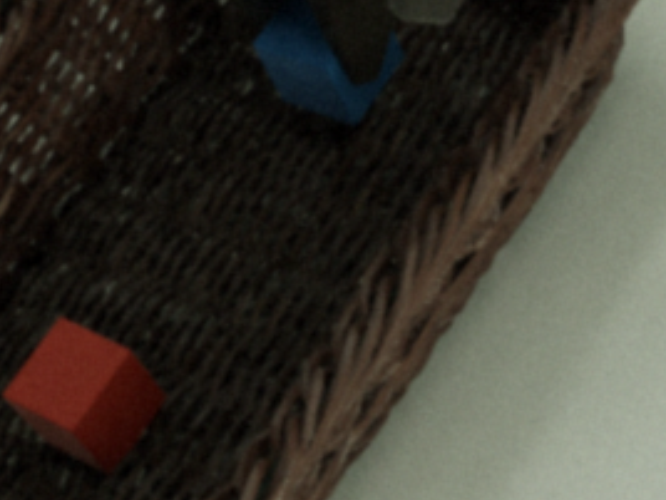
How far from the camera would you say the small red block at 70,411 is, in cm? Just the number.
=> 62.6
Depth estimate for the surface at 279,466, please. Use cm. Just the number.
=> 56.0
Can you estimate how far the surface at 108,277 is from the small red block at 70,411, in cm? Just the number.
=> 7.3
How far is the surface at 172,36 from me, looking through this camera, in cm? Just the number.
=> 74.3
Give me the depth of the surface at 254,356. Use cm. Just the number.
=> 65.3
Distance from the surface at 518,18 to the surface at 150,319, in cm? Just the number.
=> 15.2
